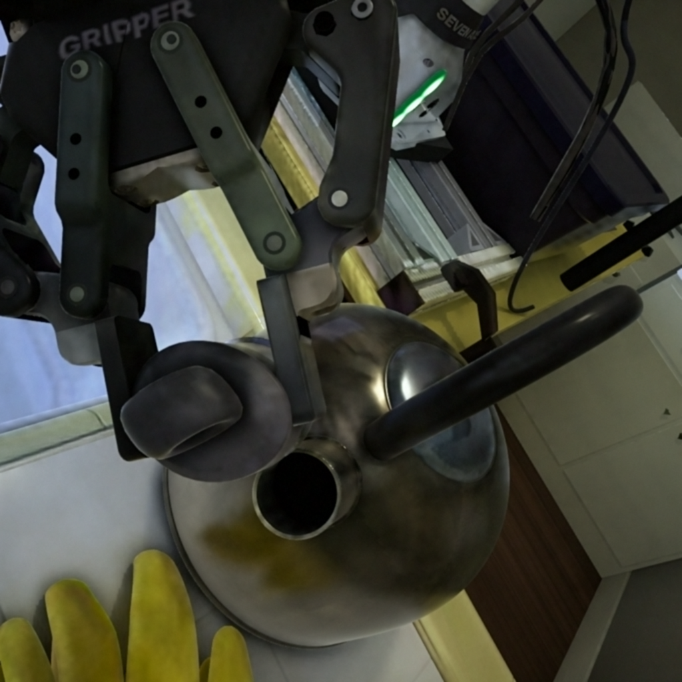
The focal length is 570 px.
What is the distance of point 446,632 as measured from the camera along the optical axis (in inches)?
15.69

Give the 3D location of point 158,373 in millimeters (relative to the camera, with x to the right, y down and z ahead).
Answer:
(-45, 8, 142)

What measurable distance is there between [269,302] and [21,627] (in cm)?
18.7

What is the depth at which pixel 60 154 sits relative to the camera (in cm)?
14.4

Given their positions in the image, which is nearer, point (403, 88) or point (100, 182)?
point (100, 182)

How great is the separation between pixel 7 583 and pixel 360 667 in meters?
0.207

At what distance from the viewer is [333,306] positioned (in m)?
0.154

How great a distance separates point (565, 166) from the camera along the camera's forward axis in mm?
554

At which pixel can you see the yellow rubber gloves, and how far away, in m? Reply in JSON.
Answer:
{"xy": [164, 605], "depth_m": 0.258}

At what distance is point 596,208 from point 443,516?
0.540 m

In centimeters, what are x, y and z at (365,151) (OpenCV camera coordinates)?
(0.6, -4.6, 13.8)

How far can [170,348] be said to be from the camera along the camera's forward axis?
144mm

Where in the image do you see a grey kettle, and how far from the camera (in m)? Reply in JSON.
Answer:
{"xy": [303, 564], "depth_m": 0.258}

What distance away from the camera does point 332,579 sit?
258 mm

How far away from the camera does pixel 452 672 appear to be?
386mm

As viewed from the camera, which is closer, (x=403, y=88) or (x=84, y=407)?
(x=84, y=407)

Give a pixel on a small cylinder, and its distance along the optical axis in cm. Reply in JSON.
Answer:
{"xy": [228, 395], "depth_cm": 12.7}

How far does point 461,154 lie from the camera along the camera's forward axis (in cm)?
77.0

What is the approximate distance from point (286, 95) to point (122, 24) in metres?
0.459

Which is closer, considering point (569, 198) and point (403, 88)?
point (403, 88)
